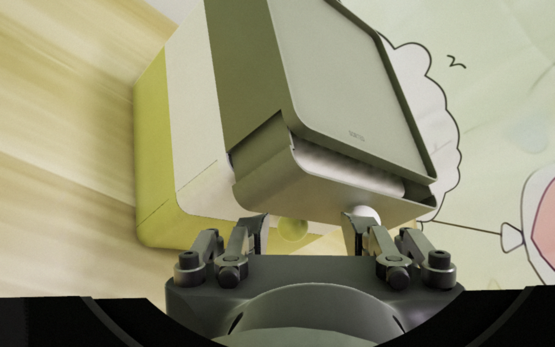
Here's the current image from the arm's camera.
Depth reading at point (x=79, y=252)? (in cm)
33.5
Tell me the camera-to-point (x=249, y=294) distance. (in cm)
11.9
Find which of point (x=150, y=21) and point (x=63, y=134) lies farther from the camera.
point (x=150, y=21)
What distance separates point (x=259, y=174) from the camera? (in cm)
26.7
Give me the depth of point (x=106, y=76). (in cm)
43.9
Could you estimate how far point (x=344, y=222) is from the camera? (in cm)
21.8
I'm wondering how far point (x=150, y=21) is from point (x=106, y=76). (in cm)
13.4
